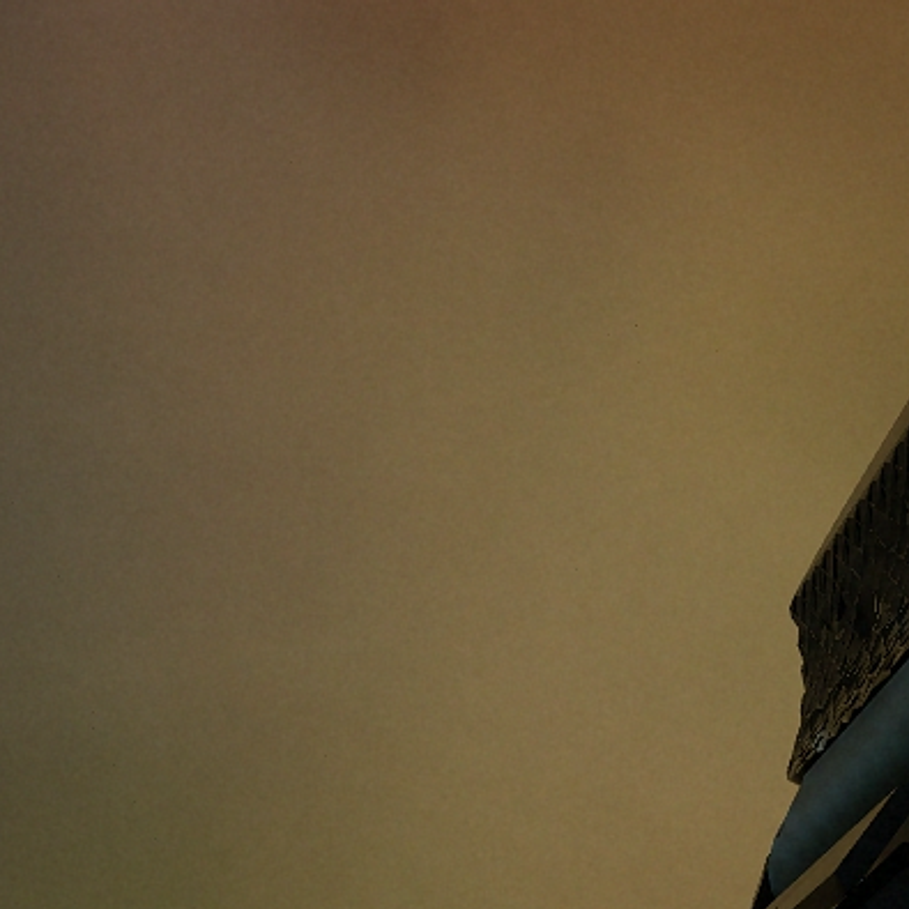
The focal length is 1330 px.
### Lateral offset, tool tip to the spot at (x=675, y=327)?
9.4 cm right

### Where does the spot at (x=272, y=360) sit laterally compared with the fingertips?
1.8 cm left

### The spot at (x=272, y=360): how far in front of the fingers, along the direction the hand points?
12.2 cm

